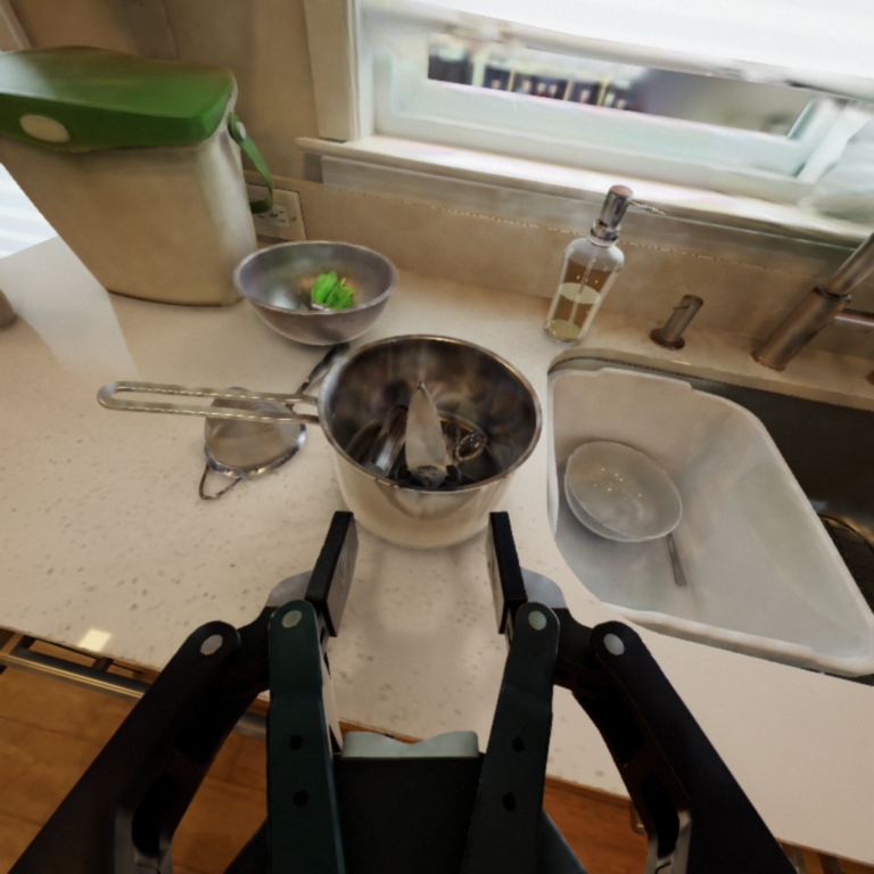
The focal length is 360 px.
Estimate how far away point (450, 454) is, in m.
0.366
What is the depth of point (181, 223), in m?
0.427
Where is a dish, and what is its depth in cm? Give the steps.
Location: (629, 486)
Edge pixels: (565, 491), (677, 491)
Apparent size = 677 − 565 = 112 px
Physical size ≈ 17.6 cm
Distance = focal length × physical size ÷ apparent size = 360 × 17.6 ÷ 112 = 56.6 cm
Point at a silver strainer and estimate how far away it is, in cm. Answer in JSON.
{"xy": [255, 448], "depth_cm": 33.2}
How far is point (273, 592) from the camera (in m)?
0.112
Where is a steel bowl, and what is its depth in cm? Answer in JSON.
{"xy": [298, 268], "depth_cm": 52.4}
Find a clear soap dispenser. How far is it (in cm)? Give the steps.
Location: (586, 261)
Edge pixels: (566, 247), (615, 279)
Apparent size = √((615 − 566)² + (279 − 247)²) = 59 px
Physical size ≈ 7.5 cm
Distance = focal length × physical size ÷ apparent size = 360 × 7.5 ÷ 59 = 45.8 cm
